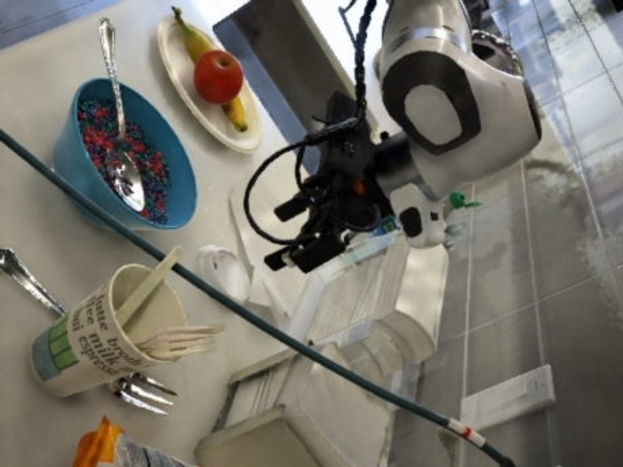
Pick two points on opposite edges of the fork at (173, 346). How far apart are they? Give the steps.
Real size ≈ 2.4 cm
Endpoints: (172, 327), (175, 357)
Size in pixels = sqrt((175 - 172)^2 + (357 - 327)^2) = 30 px
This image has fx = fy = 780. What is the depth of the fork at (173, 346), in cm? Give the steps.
Distance from the camera = focal length * real size / size in pixels = 780 * 2.4 / 30 = 62.4 cm
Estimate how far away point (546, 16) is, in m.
2.399
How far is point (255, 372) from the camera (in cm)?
87.0
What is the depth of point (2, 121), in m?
0.757
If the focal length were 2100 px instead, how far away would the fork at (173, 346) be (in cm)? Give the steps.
Distance from the camera = focal length * real size / size in pixels = 2100 * 2.4 / 30 = 168.0 cm
